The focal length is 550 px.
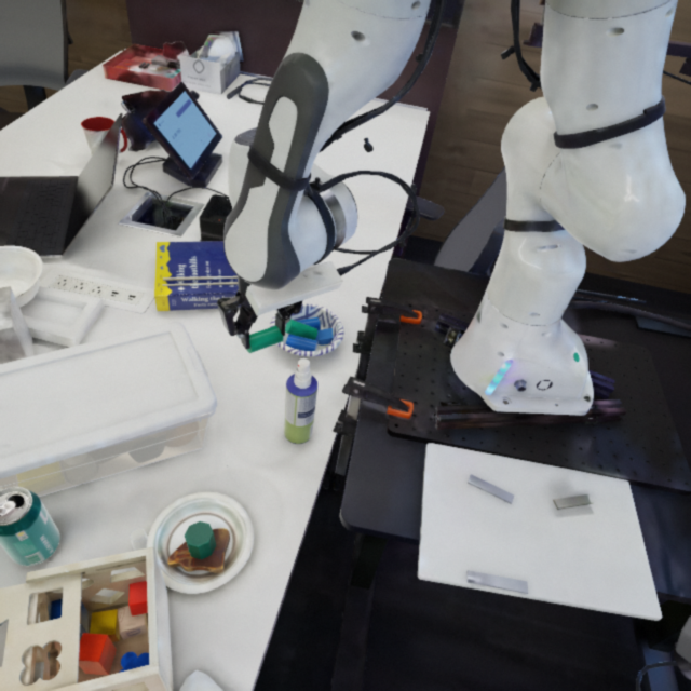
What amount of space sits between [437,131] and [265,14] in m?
0.87

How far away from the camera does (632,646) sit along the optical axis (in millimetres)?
1511

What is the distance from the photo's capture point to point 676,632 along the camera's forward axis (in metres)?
1.34

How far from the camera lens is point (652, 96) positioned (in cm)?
51.6

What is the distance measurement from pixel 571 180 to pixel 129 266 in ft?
3.23

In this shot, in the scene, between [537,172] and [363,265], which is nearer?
[537,172]

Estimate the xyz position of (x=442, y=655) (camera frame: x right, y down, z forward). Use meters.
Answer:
(0.255, 0.818, 1.438)

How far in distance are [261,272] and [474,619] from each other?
4.323 feet

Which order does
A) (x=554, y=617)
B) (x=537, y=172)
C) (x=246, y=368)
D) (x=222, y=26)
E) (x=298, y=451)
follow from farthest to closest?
(x=222, y=26) > (x=554, y=617) > (x=246, y=368) > (x=298, y=451) > (x=537, y=172)

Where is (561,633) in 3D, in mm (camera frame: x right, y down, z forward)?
(601, 798, 1513)

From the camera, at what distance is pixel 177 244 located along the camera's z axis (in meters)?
1.23

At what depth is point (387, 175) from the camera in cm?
69.5

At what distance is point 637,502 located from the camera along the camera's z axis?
780mm

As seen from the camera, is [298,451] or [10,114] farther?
[10,114]

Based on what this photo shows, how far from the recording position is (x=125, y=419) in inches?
31.63

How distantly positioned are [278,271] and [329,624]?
119.4cm

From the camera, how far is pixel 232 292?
1149 millimetres
